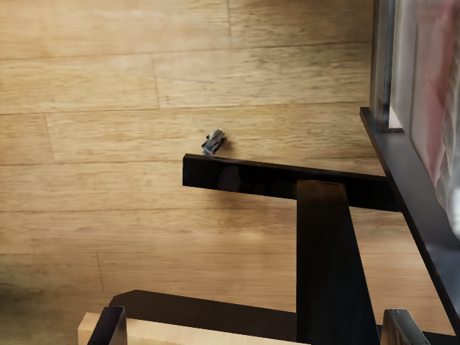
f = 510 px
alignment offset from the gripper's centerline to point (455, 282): right by 0.207 meters; down by 0.135 meters
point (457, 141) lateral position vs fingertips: right by 0.207 meters
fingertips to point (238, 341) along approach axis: 0.337 meters
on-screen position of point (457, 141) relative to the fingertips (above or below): above
